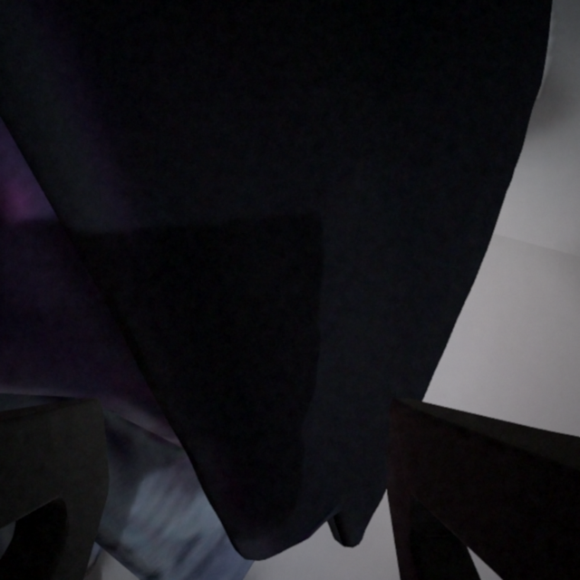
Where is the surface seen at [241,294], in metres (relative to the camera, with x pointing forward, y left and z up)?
(0.087, 0.007, -0.001)

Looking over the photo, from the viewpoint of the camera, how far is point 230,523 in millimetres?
118

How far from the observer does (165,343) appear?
8.1 cm

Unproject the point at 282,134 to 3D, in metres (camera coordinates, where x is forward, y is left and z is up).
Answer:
(0.080, 0.001, 0.022)

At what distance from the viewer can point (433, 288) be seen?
0.501 feet

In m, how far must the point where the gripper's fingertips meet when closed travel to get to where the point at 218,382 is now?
0.016

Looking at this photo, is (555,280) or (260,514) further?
(555,280)

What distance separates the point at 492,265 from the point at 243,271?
1.041 feet

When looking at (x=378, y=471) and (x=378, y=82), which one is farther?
(x=378, y=471)

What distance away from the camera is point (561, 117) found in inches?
12.95

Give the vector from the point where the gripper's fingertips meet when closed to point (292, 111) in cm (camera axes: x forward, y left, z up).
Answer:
(0.0, -0.6, 4.6)

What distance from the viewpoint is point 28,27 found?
1.99 inches

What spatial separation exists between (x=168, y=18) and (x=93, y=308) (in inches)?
2.11

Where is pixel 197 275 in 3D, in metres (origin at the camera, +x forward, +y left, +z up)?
(0.079, 0.013, 0.002)

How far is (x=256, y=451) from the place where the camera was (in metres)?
0.110

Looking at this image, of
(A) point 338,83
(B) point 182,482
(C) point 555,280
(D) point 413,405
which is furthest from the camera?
(C) point 555,280

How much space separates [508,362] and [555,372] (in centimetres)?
2.4

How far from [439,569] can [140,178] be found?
54mm

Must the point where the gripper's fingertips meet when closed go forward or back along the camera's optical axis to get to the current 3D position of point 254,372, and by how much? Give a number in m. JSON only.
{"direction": "forward", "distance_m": 0.018}

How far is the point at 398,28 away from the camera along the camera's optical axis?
0.096 m

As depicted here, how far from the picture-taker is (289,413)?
11.2 cm

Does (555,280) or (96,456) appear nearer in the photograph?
(96,456)

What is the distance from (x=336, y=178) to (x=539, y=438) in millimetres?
61

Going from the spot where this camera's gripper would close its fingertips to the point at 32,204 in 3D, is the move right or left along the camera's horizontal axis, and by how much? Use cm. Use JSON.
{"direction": "left", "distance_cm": 3.1}

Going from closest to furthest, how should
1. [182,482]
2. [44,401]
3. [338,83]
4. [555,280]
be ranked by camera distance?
[338,83], [44,401], [182,482], [555,280]

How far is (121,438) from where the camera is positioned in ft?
0.449

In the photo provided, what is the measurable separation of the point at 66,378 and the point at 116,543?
74 millimetres
